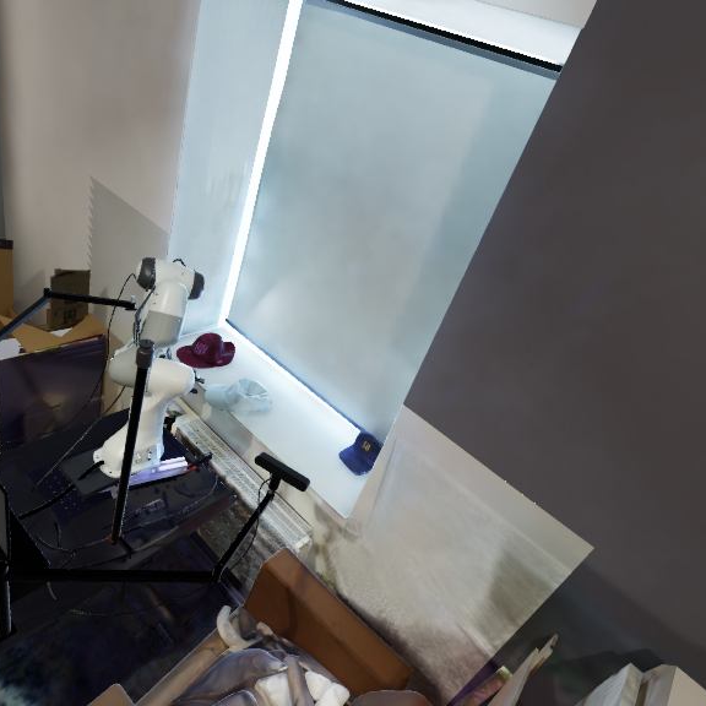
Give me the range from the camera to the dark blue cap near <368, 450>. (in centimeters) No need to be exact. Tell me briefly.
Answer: In camera coordinates, the dark blue cap near <368, 450> has a depth of 200 centimeters.
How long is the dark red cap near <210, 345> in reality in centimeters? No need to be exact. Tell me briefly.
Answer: The longest side of the dark red cap near <210, 345> is approximately 27 centimeters.
